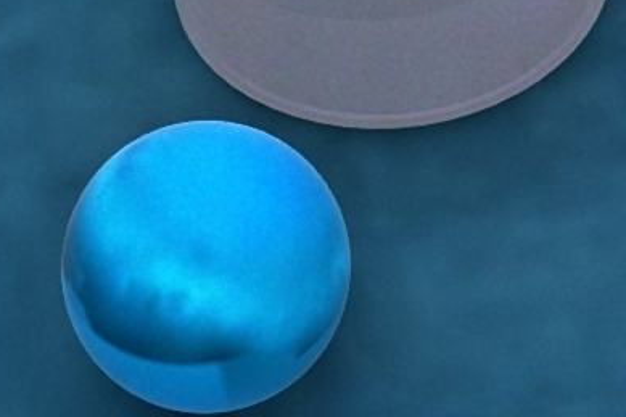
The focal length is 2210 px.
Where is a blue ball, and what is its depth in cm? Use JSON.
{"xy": [177, 322], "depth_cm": 37.4}
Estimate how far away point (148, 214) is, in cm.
37.6
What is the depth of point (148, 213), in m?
0.376
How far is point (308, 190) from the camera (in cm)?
38.7
